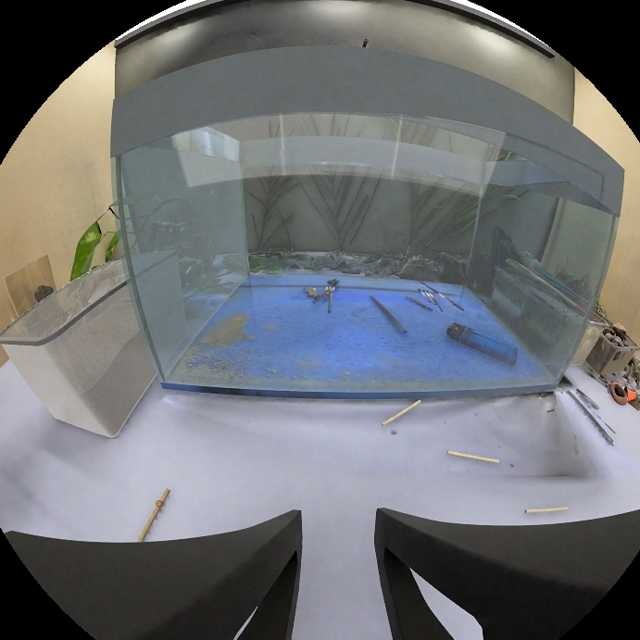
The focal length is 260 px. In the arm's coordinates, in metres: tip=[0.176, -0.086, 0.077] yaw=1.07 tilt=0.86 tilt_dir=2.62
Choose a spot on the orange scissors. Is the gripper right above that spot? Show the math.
Orange scissors: pixel (614, 384)
Going straight down, the gripper lands at: (331, 554)
Offset right in the picture ≈ 0.382 m
Offset up in the picture ≈ 0.101 m
Picture right, in the arm's axes = (cos(yaw), sin(yaw)) = (cos(1.07), sin(1.07)) = (0.480, 0.877)
Picture up, in the arm's axes = (-sin(yaw), cos(yaw)) = (-0.877, 0.480)
Move = offset right * picture right + offset up * picture up = 0.382 * (0.480, 0.877) + 0.101 * (-0.877, 0.480) = (0.095, 0.383) m
New position = tip + move = (0.176, -0.086) + (0.095, 0.383) = (0.271, 0.297) m
Length of the move = sqrt(0.095^2 + 0.383^2) = 0.395 m
Lined up (within 0.02 m)? 0.395 >= 0.02, so no
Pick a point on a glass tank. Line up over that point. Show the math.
Glass tank: pixel (367, 278)
Going straight down, the gripper lands at: (331, 554)
Offset right in the picture ≈ 0.018 m
Offset up in the picture ≈ 0.116 m
Picture right, in the arm's axes = (cos(yaw), sin(yaw)) = (cos(1.07), sin(1.07)) = (0.480, 0.877)
Picture up, in the arm's axes = (-sin(yaw), cos(yaw)) = (-0.877, 0.480)
Move = offset right * picture right + offset up * picture up = 0.018 * (0.480, 0.877) + 0.116 * (-0.877, 0.480) = (-0.093, 0.071) m
New position = tip + move = (0.176, -0.086) + (-0.093, 0.071) = (0.083, -0.015) m
Length of the move = sqrt((-0.093)^2 + 0.071^2) = 0.117 m
Lined up before moving (within 0.02 m)? 0.117 >= 0.02, so no
